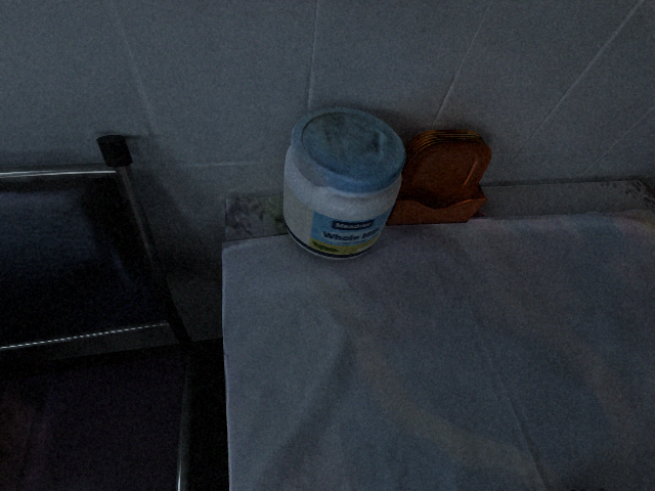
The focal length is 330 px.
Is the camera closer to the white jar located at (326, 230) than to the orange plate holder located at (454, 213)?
Yes
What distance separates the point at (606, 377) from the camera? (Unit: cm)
In camera coordinates, the point at (606, 377) has a depth of 47.8 centimeters.
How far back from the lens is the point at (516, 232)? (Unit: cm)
The point at (516, 232) has a depth from the camera of 61.0 centimeters.
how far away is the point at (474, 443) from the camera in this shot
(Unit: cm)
The photo places the point at (474, 443) at a depth of 40.9 centimeters.
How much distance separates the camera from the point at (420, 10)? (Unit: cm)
The point at (420, 10) has a depth from the camera of 37.7 centimeters.
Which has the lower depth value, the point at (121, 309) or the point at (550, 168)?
For the point at (121, 309) versus the point at (550, 168), closer to the camera is the point at (121, 309).
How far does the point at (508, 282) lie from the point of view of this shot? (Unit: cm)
The camera is separated from the point at (508, 282) by 54.6 centimeters.
